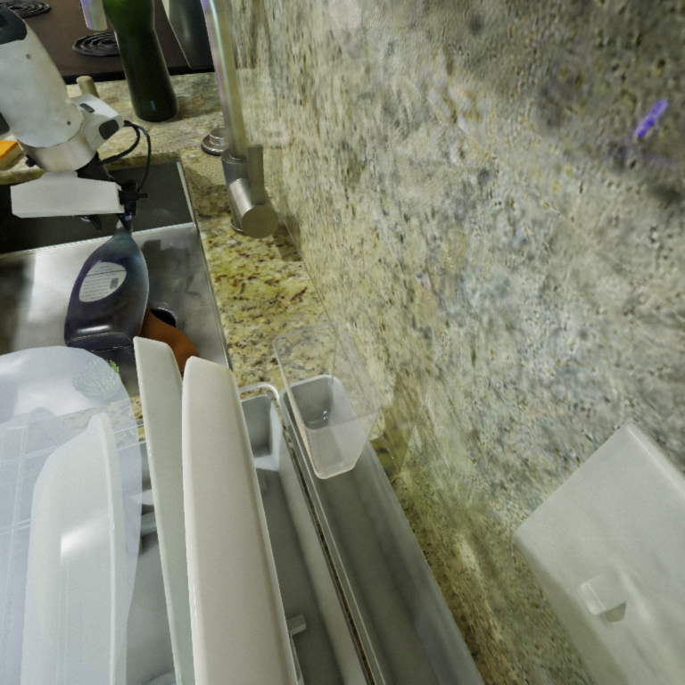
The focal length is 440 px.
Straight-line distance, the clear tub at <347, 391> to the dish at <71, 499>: 185 mm.
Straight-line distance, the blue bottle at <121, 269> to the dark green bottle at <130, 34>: 412 mm.
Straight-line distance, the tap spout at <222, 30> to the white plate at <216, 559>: 536 mm.
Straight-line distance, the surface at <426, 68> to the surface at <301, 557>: 327 mm.
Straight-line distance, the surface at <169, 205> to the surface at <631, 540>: 895 mm.
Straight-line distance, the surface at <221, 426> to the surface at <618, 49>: 143 mm.
